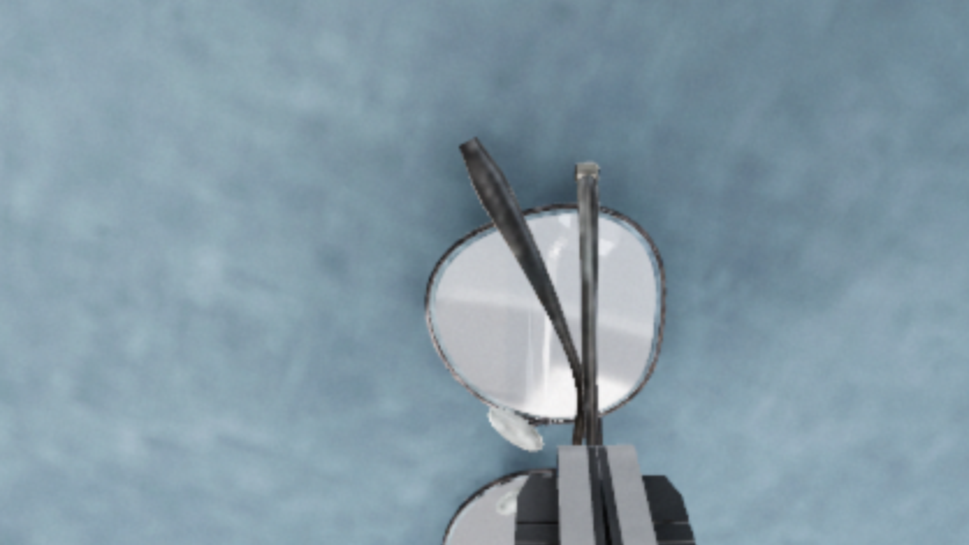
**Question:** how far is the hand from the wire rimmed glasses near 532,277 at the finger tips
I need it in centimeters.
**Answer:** 4.3 centimetres.

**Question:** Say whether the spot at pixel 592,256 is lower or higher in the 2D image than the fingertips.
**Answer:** Higher.

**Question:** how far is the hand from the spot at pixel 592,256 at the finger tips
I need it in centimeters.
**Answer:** 4.5 centimetres.

